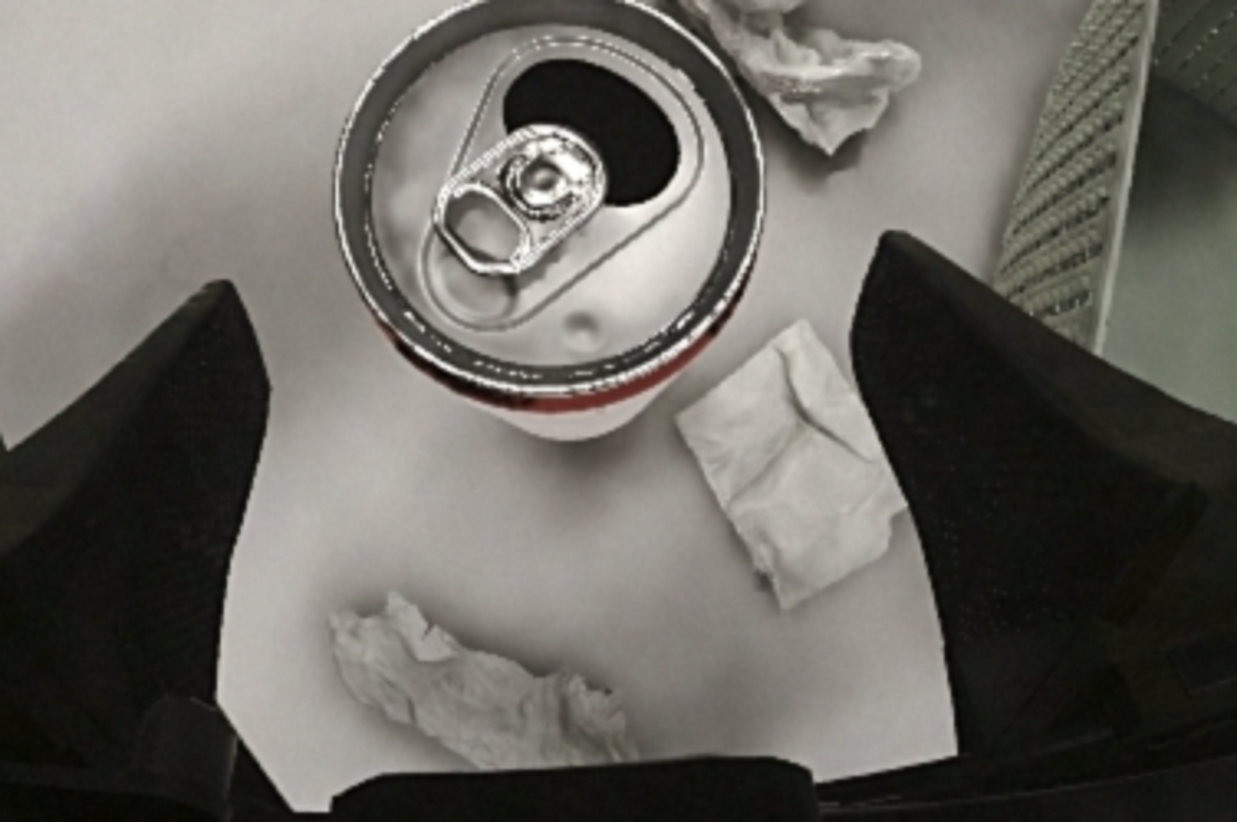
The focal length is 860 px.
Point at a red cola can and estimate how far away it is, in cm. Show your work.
Pixel: (511, 218)
Endpoints: (398, 349), (703, 44)
Size in the image = √((703 - 398)² + (349 - 44)²) = 431 px
True size ≈ 5.5 cm
Distance = focal length × true size / size in the image = 860 × 5.5 / 431 = 11.0 cm
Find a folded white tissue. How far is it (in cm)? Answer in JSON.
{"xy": [778, 488], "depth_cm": 23.3}
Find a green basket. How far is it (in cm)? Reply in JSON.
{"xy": [1166, 208], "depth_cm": 25.1}
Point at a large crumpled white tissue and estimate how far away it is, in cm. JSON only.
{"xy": [472, 692], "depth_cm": 21.7}
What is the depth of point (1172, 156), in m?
0.256
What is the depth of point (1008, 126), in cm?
26.0
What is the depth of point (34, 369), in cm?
24.8
